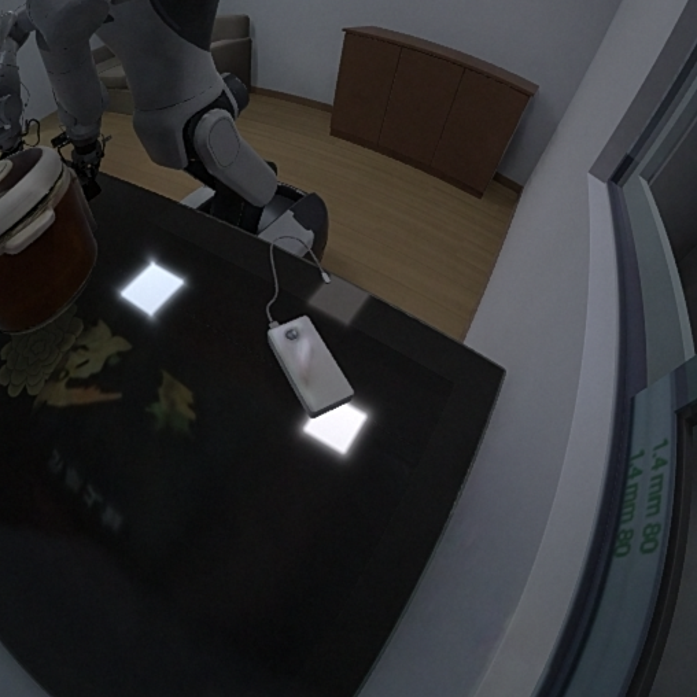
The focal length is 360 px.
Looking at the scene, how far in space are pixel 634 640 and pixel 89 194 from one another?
1.176 metres

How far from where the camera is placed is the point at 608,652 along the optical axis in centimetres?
14.4

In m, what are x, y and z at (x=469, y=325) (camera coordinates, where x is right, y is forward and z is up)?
(0.524, 1.516, 0.103)

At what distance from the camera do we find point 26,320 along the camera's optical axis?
45.7cm

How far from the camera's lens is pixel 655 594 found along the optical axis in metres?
0.143

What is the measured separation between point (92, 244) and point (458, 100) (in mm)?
2100

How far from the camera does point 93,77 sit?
400 mm

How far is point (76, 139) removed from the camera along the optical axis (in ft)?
1.764

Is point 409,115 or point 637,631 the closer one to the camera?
point 637,631

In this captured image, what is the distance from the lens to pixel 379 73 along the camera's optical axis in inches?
73.00

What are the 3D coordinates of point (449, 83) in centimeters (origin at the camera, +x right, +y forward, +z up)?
(57.7, 170.9, 158.7)

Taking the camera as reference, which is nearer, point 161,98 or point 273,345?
point 273,345

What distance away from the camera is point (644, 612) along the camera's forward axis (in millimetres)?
141

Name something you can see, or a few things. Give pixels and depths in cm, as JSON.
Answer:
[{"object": "white power bank", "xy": [308, 347], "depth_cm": 53.5}]

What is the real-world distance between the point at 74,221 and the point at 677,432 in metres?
0.841

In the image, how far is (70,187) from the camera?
44.8 cm

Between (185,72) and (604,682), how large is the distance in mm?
1096

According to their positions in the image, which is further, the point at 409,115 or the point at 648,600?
the point at 409,115
